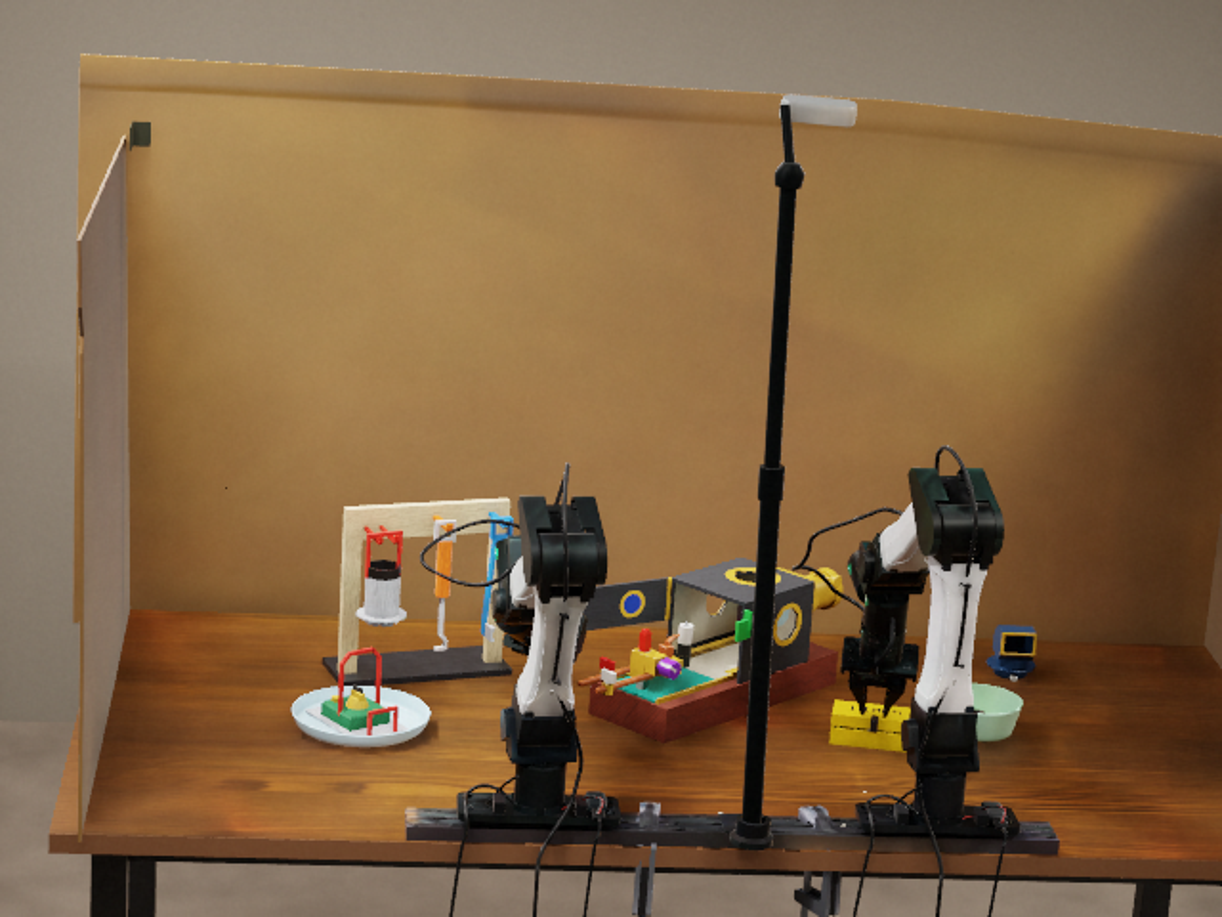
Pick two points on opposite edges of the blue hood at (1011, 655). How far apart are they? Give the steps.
True size ~ 8.3 cm
Edges: (1011, 625), (1011, 682)
Size in the image = 682 - 625 = 57 px
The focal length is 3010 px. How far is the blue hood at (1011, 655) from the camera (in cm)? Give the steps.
Depth = focal length * true size / size in the image = 3010 * 8.3 / 57 = 438.3 cm
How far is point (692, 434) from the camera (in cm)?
439.8
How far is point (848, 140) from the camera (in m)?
4.291
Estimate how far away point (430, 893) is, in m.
5.347
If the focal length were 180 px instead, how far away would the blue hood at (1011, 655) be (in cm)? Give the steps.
Depth = focal length * true size / size in the image = 180 * 8.3 / 57 = 26.2 cm
